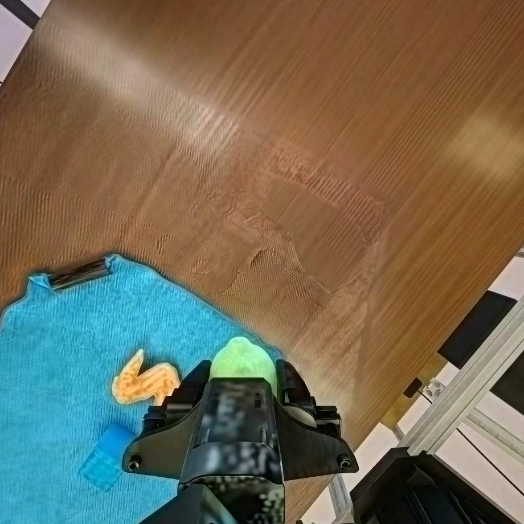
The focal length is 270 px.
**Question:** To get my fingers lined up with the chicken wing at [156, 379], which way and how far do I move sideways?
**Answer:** 0.072m left.

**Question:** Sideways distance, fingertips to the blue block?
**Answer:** 0.113m left.

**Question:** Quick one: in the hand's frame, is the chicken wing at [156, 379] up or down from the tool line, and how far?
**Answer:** 0.027m down.

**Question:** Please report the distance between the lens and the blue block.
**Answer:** 0.216m.

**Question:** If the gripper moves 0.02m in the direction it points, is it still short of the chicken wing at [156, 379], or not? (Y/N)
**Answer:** Y.

